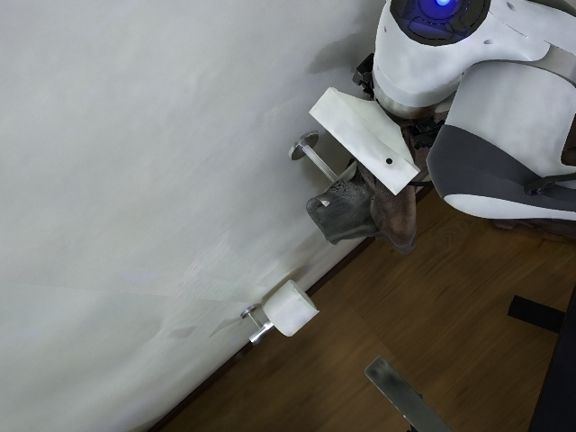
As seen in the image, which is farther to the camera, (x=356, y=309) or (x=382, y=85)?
(x=356, y=309)

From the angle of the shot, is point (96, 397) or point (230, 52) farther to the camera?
point (96, 397)

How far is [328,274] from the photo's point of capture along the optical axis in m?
1.715

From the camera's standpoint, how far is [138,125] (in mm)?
472

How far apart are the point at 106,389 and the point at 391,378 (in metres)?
0.635

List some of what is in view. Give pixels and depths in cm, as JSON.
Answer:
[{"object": "toilet roll", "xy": [297, 306], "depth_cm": 128.6}, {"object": "grey towel", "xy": [346, 225], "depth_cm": 87.6}]

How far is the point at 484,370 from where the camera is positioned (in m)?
1.657

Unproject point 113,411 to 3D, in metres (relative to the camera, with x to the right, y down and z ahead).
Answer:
(-0.421, 0.473, 1.229)

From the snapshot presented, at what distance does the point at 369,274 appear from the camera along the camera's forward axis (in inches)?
70.94

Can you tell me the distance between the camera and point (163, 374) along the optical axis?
4.191 feet

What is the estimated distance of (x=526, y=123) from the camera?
0.386 metres

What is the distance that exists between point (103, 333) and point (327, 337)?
3.629 feet

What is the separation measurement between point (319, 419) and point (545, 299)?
2.804 feet

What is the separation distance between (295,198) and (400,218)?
0.195 metres

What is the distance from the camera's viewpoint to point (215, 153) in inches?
23.90

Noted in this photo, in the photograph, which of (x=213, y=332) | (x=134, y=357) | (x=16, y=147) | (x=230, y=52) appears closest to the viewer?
(x=16, y=147)

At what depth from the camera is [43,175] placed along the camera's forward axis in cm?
44.0

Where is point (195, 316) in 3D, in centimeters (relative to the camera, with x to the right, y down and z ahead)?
(-19.5, 21.2, 107.4)
